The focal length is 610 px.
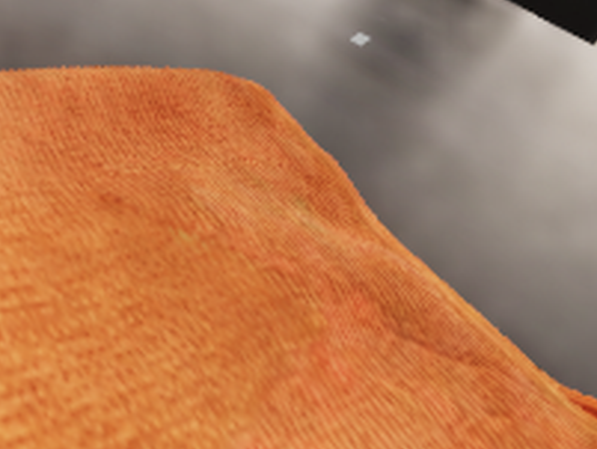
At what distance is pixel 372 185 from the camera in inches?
8.13

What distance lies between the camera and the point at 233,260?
12.0 cm

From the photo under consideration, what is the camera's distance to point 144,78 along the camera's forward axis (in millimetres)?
161

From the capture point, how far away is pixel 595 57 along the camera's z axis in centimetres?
51.7

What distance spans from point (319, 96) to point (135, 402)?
0.18 metres

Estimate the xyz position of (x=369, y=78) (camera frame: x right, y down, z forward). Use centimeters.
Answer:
(2.3, -5.8, 28.2)

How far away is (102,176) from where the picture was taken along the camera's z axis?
0.13m

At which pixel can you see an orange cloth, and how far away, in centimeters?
(123, 367), 9.2 centimeters

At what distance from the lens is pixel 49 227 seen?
0.355ft

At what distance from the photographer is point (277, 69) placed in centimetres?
24.7

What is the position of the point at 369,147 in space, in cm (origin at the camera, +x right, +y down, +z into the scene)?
(2.0, -2.4, 22.8)

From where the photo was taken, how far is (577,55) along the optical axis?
49.9 centimetres
